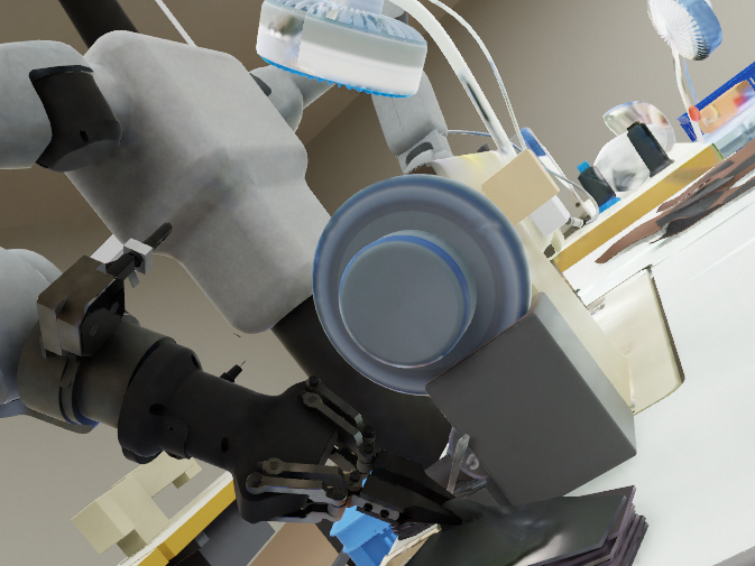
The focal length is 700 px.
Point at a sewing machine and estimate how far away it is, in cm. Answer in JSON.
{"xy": [457, 240], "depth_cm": 40.6}
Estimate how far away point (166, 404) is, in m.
0.389
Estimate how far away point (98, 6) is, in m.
0.908
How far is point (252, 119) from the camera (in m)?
0.952
